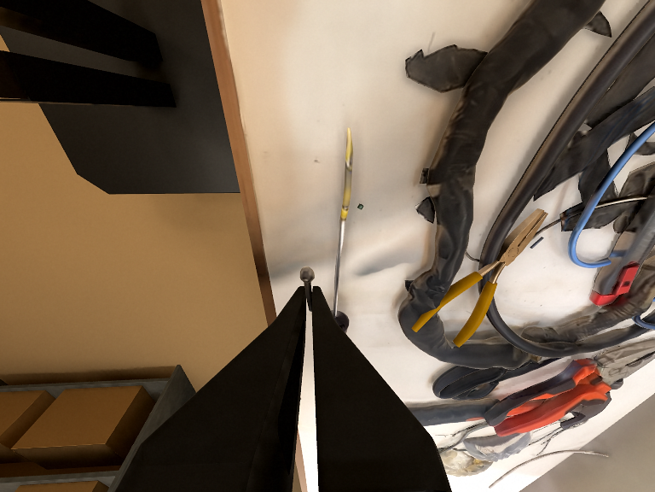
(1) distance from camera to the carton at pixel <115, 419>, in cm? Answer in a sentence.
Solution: The z-distance from the camera to the carton at pixel <115, 419> is 128.7cm.
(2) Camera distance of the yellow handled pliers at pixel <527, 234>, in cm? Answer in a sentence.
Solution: The yellow handled pliers at pixel <527, 234> has a depth from the camera of 16.4cm.
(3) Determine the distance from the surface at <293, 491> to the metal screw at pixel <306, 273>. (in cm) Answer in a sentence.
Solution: The actual distance between the surface at <293, 491> and the metal screw at pixel <306, 273> is close to 183.2cm.
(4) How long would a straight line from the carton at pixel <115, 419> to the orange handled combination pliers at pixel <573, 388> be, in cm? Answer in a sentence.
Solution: The vector from the carton at pixel <115, 419> to the orange handled combination pliers at pixel <573, 388> has a length of 199.6cm.
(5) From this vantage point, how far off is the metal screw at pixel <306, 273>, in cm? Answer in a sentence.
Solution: The z-distance from the camera to the metal screw at pixel <306, 273> is 9.6cm.
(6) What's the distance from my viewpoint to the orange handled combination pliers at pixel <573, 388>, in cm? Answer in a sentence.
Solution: Looking through the camera, the orange handled combination pliers at pixel <573, 388> is about 25.9cm away.
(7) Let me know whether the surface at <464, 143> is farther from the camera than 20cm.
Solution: no
